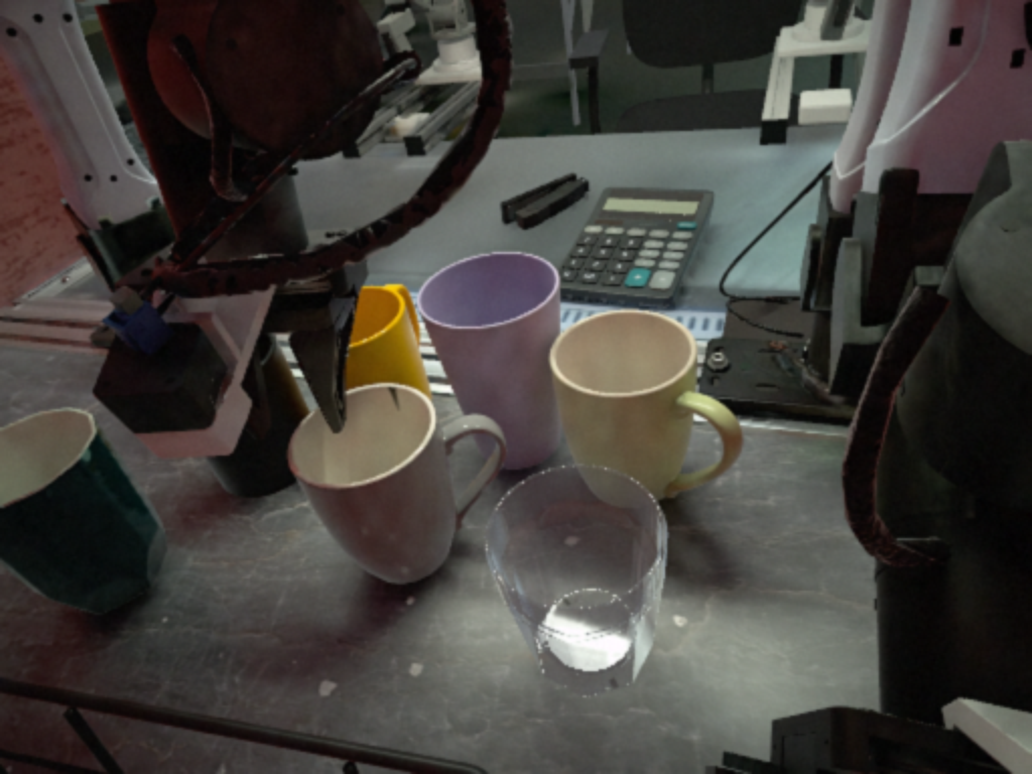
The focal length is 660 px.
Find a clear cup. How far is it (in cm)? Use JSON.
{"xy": [575, 577], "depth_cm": 36.0}
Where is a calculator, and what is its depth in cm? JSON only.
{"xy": [609, 250], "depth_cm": 62.1}
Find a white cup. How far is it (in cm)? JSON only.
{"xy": [408, 474], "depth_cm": 33.1}
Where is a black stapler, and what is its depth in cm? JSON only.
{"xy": [565, 194], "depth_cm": 74.7}
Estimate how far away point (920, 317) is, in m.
0.135
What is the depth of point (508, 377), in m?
0.391
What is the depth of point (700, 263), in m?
0.621
